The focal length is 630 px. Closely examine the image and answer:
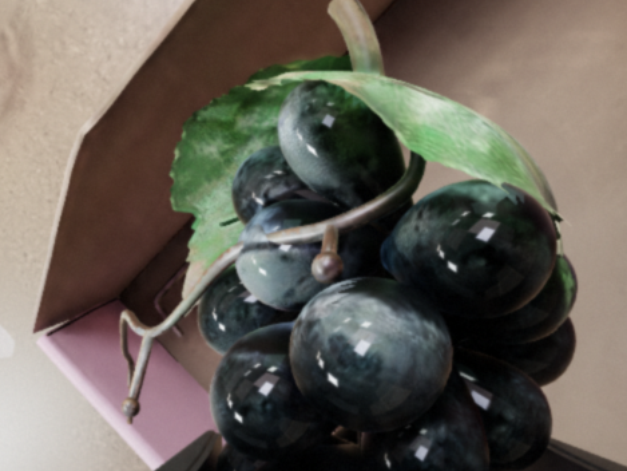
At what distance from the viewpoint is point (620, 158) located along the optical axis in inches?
8.14

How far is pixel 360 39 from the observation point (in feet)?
0.30

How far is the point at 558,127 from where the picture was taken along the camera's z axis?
20.8cm

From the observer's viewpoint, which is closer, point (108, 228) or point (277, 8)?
point (277, 8)

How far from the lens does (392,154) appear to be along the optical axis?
8.9cm

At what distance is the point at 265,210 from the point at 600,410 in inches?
6.98

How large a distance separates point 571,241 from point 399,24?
0.09 m

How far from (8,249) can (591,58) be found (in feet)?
0.73

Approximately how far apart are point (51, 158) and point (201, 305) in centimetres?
15.3

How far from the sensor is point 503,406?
0.302ft

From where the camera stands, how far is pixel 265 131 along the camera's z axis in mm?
114

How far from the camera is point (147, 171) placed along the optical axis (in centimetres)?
15.6

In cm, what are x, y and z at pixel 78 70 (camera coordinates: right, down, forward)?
(-8.9, -6.2, 23.2)

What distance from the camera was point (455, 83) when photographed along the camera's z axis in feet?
0.69

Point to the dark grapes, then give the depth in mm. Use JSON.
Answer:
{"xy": [408, 369], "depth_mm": 63}

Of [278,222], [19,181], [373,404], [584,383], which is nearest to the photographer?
[373,404]

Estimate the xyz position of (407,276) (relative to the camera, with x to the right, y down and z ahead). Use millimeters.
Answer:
(11, 5, 76)

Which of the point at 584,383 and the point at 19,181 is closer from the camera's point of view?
the point at 584,383
